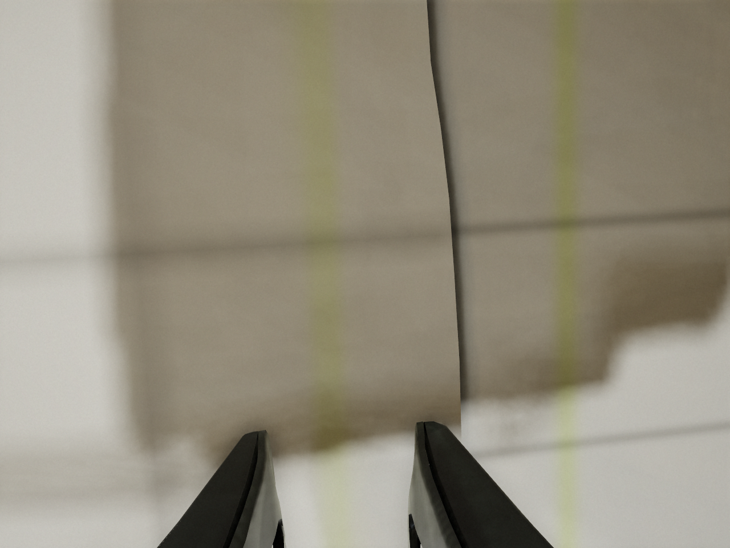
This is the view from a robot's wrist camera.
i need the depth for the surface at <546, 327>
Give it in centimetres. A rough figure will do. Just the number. 12
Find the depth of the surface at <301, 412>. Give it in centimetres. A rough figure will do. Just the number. 12
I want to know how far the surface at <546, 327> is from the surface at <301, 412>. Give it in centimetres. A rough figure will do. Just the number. 5
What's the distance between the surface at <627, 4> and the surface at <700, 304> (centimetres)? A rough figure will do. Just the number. 6
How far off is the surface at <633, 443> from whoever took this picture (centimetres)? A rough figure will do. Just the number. 13
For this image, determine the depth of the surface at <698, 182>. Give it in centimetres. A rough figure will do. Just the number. 13
